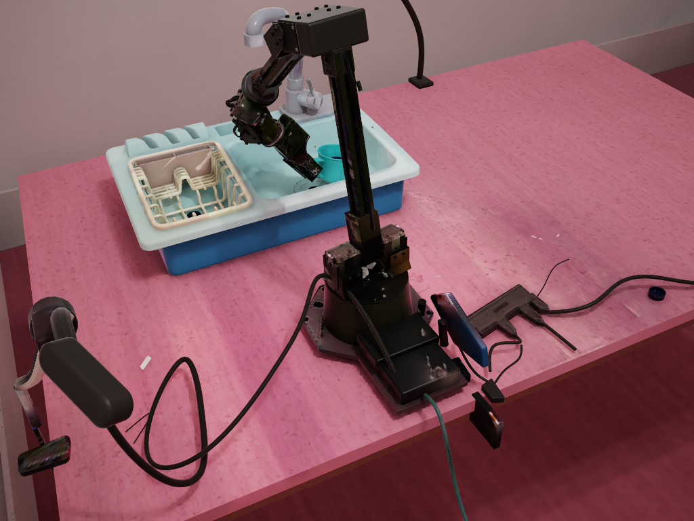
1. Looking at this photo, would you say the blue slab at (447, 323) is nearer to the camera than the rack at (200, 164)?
Yep
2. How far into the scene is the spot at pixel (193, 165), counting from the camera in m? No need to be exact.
Approx. 1.1 metres
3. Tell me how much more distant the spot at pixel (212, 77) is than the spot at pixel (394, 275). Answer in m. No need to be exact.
Approx. 1.5 metres
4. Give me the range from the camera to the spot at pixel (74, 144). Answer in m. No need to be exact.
Approx. 2.3 metres
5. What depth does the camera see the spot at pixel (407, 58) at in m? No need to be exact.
Approx. 2.6 metres
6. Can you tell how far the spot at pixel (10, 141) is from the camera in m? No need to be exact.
Approx. 2.2 metres
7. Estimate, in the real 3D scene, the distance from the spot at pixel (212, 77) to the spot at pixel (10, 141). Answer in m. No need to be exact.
Approx. 0.6 metres
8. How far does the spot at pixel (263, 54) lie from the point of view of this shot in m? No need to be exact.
Approx. 2.4 metres
